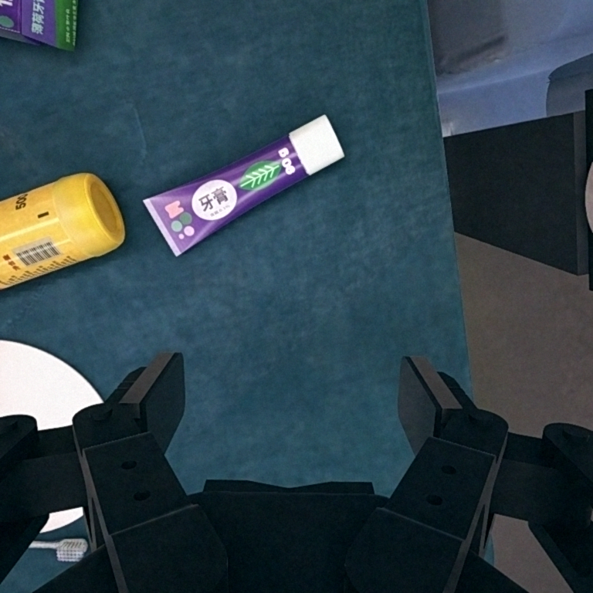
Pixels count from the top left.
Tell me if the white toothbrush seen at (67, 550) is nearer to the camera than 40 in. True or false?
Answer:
true
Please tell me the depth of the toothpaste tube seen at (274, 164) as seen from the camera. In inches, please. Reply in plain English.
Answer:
13.8 in or so.
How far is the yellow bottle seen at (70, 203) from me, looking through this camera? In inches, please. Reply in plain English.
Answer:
I'd say 12.9 in.
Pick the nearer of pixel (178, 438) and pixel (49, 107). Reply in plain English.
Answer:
Going with pixel (49, 107).
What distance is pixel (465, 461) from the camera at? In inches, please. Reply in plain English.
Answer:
Approximately 3.2 in.
